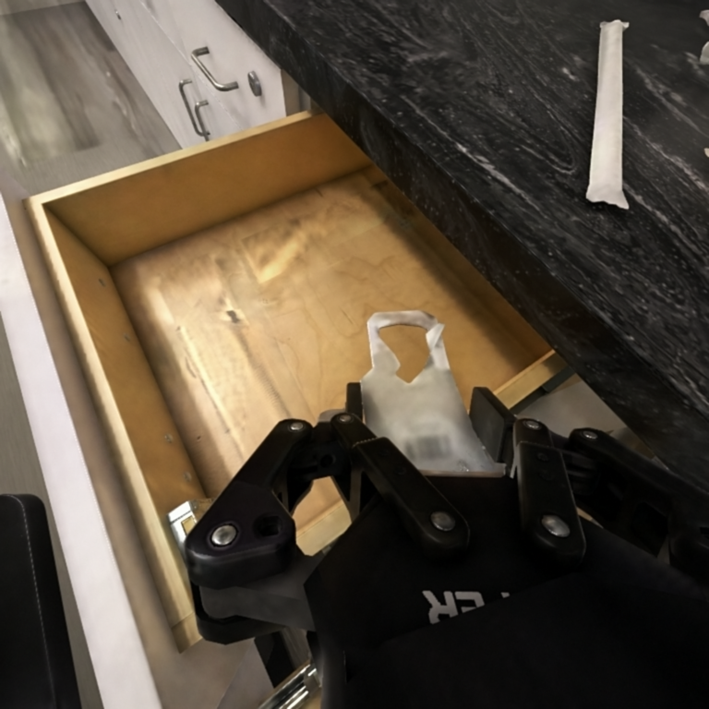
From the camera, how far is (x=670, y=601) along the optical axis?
0.038 metres

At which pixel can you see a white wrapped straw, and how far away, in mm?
(610, 178), 180 mm

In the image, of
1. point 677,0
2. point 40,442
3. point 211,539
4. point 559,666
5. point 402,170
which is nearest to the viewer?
point 559,666

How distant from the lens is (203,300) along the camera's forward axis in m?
0.320

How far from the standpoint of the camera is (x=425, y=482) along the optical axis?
0.269 feet

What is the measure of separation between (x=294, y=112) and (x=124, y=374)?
33.4cm

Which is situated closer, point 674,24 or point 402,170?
point 402,170

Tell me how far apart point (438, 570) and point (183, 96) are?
0.903 meters

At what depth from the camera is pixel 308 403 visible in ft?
0.929

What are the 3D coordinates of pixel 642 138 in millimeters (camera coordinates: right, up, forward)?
(201, 151, 218)

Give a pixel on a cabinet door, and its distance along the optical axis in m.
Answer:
(226,126), 0.581 m

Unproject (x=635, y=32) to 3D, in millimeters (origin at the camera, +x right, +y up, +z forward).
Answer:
(257, 294, 285)

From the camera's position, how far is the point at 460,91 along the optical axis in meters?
0.229

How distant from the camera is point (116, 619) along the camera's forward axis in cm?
13.6

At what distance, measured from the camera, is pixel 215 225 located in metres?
0.361

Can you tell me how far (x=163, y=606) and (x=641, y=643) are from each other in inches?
7.91

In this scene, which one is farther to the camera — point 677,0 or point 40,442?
point 677,0

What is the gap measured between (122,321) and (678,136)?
465mm

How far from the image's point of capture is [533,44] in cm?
26.4
